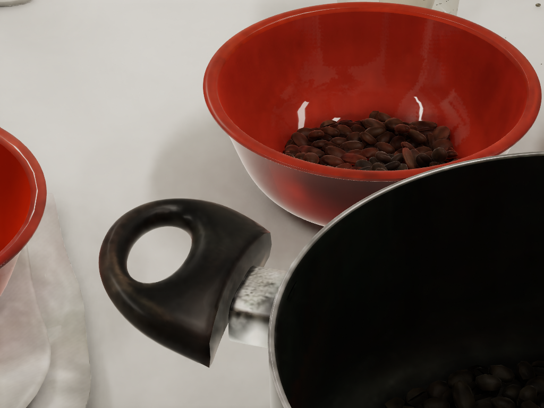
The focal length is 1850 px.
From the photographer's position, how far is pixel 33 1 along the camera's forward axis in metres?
1.081

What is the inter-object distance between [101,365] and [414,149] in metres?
0.213

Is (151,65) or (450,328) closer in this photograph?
(450,328)

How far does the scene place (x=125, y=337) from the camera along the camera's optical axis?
32.64 inches

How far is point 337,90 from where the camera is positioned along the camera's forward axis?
96.8 cm

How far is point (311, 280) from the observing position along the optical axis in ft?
2.343

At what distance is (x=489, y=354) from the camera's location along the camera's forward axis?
804mm

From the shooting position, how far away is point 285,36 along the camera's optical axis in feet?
3.126

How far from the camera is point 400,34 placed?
3.159 ft

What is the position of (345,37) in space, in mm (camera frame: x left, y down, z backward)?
(-38, -87, -965)

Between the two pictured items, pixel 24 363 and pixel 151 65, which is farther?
pixel 151 65

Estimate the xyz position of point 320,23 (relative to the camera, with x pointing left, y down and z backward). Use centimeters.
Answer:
(-2.5, -9.3, -96.0)

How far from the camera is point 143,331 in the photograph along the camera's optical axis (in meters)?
0.673

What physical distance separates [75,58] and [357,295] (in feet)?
1.096

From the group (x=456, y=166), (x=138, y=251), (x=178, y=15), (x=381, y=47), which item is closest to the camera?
(x=456, y=166)

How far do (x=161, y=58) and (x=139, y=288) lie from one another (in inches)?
14.51

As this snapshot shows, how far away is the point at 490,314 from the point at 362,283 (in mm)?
77

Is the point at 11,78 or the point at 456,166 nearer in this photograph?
the point at 456,166

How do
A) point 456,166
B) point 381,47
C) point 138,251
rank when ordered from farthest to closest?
point 381,47
point 138,251
point 456,166

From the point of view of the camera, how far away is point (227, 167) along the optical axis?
3.087 feet

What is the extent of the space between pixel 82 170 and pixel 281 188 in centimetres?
12.1

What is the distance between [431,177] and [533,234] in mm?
60

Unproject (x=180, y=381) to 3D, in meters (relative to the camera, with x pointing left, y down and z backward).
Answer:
(0.040, 0.077, -0.805)
